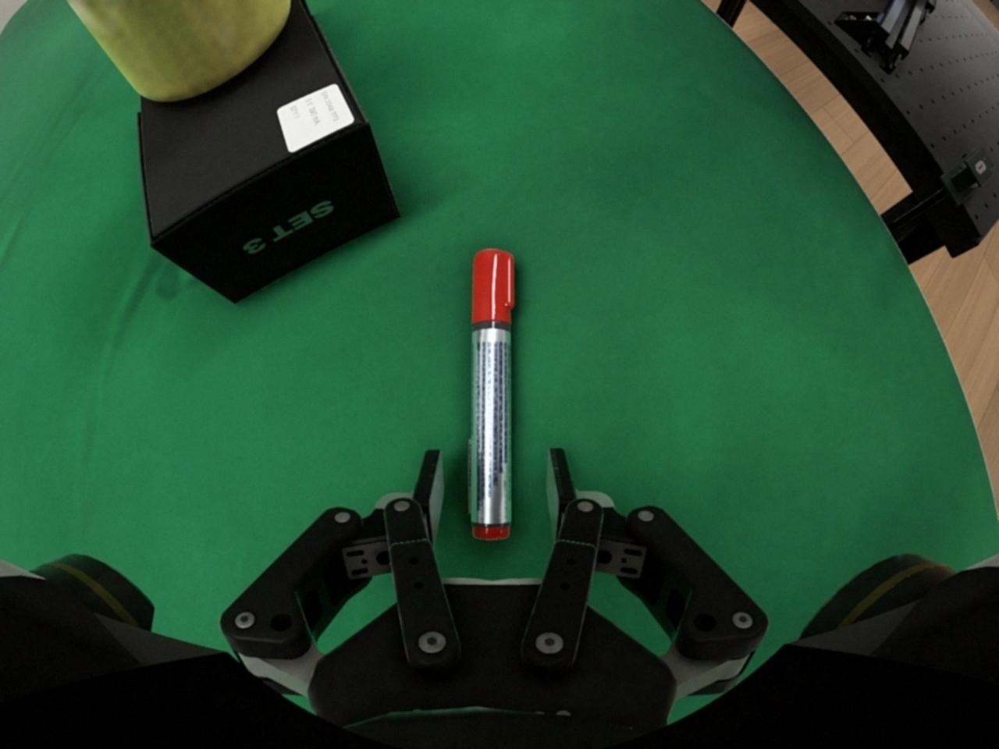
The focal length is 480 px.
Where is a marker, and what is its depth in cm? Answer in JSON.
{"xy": [488, 505], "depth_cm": 19.1}
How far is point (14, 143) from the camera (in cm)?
24.7
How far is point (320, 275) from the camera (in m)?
0.23
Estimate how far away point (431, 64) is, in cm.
25.1
